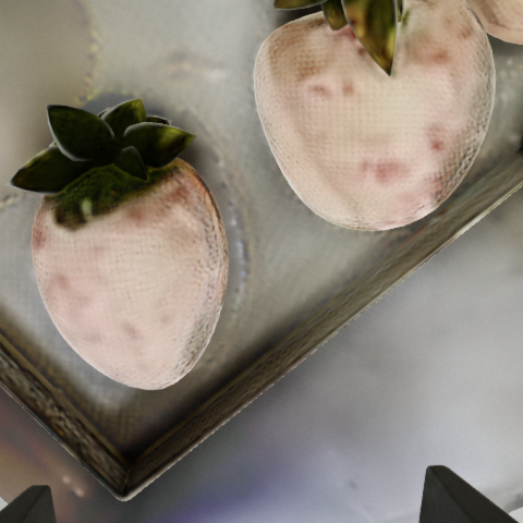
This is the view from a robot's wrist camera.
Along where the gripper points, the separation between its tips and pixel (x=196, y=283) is 7 centimeters.
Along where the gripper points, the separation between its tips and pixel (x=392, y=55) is 8 centimeters.
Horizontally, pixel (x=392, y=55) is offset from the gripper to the right.
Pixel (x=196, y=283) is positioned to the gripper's left.
